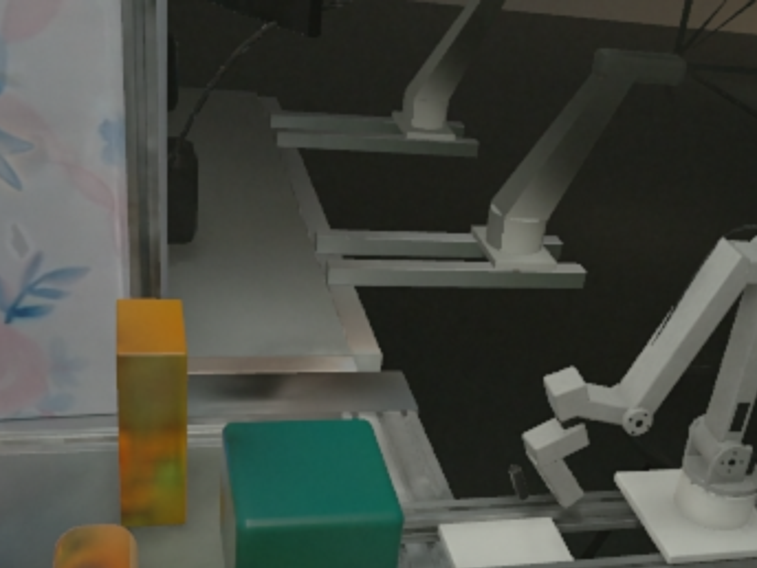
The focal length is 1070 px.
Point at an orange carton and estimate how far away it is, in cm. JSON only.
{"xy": [152, 320], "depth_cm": 98.5}
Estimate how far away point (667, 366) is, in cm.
96.8
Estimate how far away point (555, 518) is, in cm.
110.1
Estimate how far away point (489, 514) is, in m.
1.075
